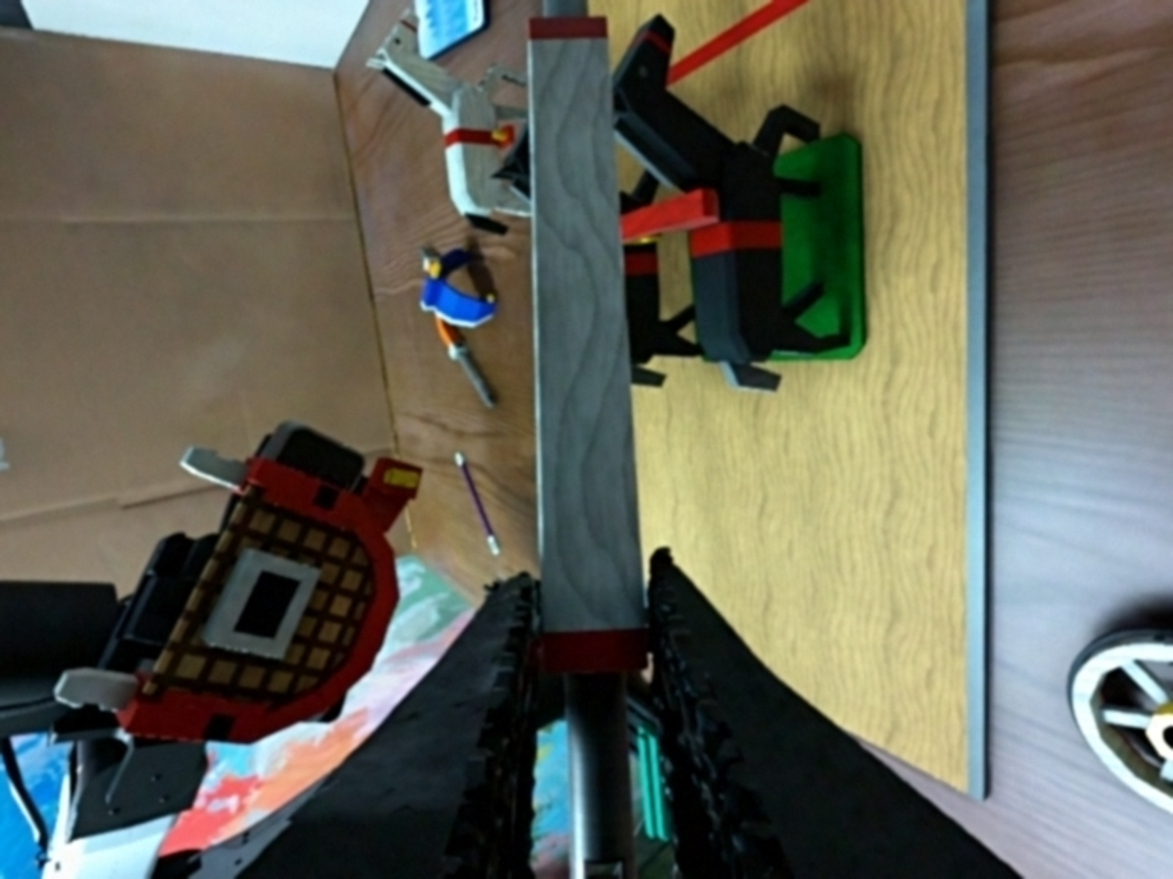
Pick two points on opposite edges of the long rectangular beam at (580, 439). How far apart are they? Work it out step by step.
Physical size ≈ 1.6 cm
Opposite edges: (537, 441), (635, 438)
Size in pixels = sqrt((635 - 537)^2 + (441 - 438)^2) = 98 px
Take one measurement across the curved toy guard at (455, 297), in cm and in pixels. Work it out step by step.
Physical size ≈ 7.3 cm
Opposite edges: (438, 261), (470, 326)
Size in pixels = sqrt((470 - 438)^2 + (326 - 261)^2) = 72 px
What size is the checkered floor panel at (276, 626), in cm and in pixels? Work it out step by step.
Physical size ≈ 5.4 cm
Opposite edges: (195, 586), (341, 659)
Size in pixels = sqrt((341 - 195)^2 + (659 - 586)^2) = 163 px
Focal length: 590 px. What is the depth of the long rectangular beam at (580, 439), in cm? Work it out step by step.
Distance from the camera = focal length * physical size / size in pixels = 590 * 1.6 / 98 = 9.6 cm
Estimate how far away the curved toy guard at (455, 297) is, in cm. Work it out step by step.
Distance from the camera = focal length * physical size / size in pixels = 590 * 7.3 / 72 = 59.8 cm
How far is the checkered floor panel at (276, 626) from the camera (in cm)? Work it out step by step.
Distance from the camera = focal length * physical size / size in pixels = 590 * 5.4 / 163 = 19.5 cm
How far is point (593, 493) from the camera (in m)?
0.095
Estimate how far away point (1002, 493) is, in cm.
25.6
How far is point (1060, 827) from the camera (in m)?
0.263
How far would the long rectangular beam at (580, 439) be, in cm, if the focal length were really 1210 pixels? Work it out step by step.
Distance from the camera = focal length * physical size / size in pixels = 1210 * 1.6 / 98 = 19.8 cm
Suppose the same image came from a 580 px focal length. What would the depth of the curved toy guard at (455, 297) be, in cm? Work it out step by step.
Distance from the camera = focal length * physical size / size in pixels = 580 * 7.3 / 72 = 58.8 cm
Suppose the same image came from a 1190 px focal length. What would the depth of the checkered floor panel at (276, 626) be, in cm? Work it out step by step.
Distance from the camera = focal length * physical size / size in pixels = 1190 * 5.4 / 163 = 39.4 cm
